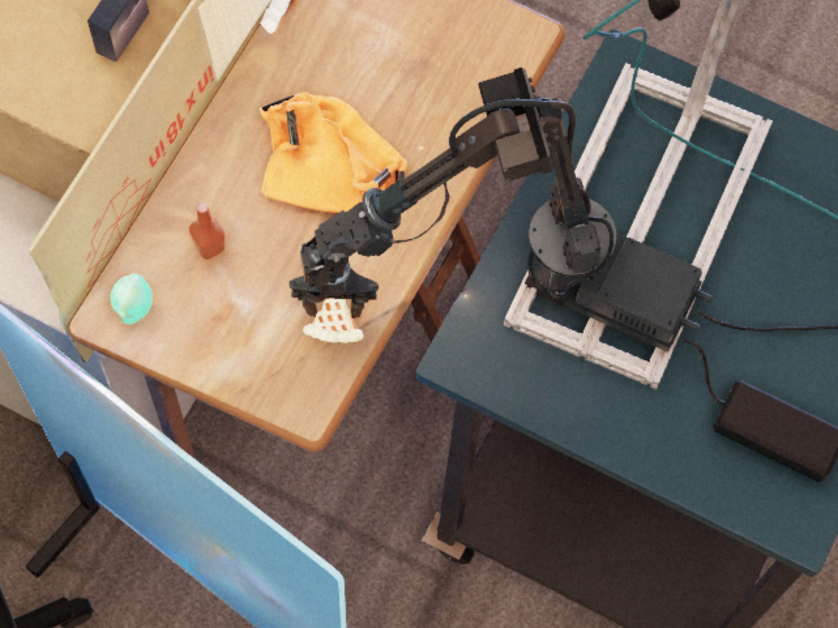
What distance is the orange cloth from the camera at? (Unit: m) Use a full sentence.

From the viewpoint of this photo, the orange cloth is 2.16 metres away.

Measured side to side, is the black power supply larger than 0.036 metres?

yep

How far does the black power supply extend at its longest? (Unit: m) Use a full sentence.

Based on the photo, the length of the black power supply is estimated at 0.14 metres.

